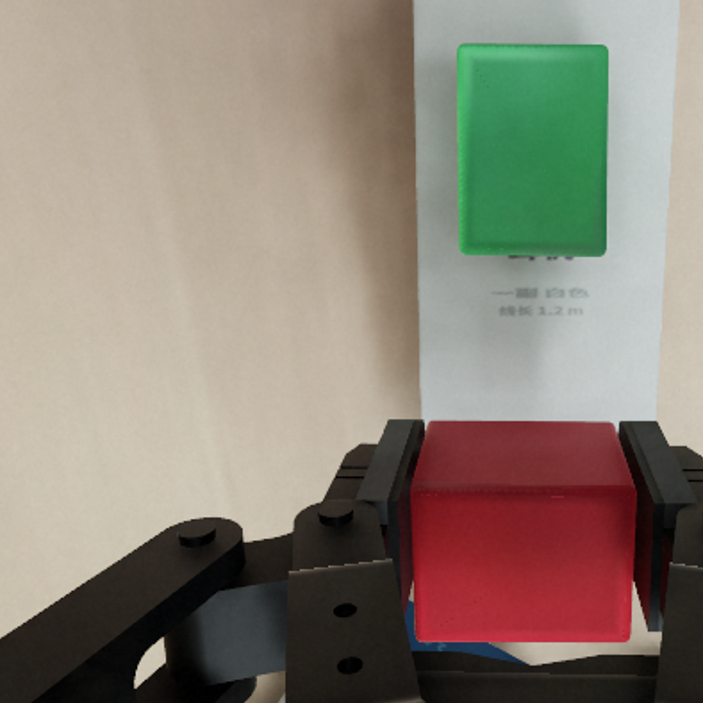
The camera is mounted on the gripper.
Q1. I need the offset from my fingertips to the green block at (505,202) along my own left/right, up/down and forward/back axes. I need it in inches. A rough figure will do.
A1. Should be 0 in left, 2 in up and 0 in forward.

